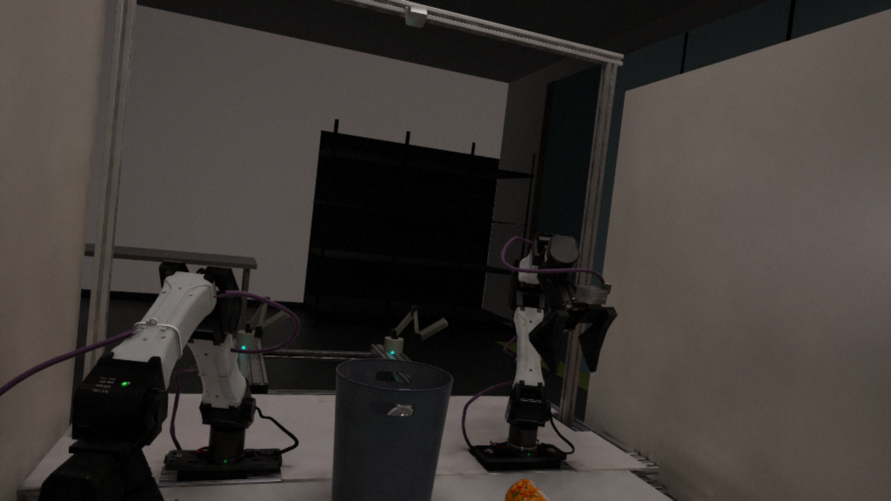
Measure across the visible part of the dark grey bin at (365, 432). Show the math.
Actual size ≈ 17.0 cm
Opposite edges: (334, 428), (442, 432)
Size in pixels = √((442 − 334)² + (432 − 428)²) = 108 px
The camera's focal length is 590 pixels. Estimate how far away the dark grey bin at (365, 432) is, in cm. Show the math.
Distance from the camera = focal length × actual size ÷ size in pixels = 590 × 17.0 ÷ 108 = 92.9 cm
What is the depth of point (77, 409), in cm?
60.8
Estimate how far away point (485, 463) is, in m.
1.247
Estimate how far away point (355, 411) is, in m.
0.889
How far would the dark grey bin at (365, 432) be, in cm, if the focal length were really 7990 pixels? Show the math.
Distance from the camera = focal length × actual size ÷ size in pixels = 7990 × 17.0 ÷ 108 = 1257.7 cm
